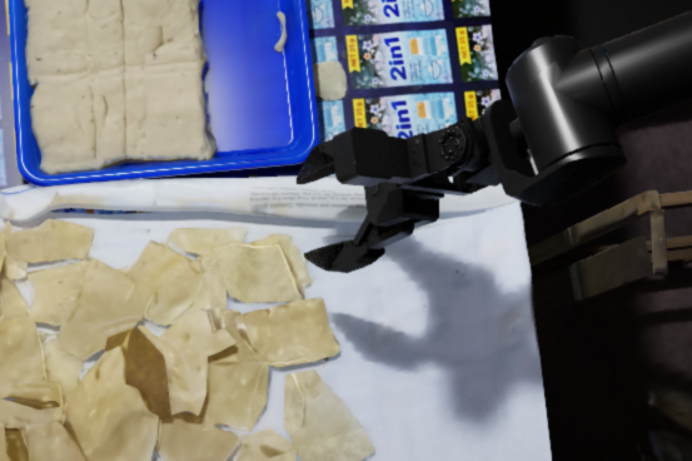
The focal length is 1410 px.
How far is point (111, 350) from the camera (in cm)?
149.3
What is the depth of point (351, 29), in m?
1.629
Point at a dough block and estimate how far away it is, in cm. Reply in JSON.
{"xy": [123, 90], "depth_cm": 156.1}
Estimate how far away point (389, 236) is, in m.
1.372
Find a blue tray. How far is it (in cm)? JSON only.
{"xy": [272, 98], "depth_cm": 159.6}
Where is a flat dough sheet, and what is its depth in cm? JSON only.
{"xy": [283, 332], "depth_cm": 152.5}
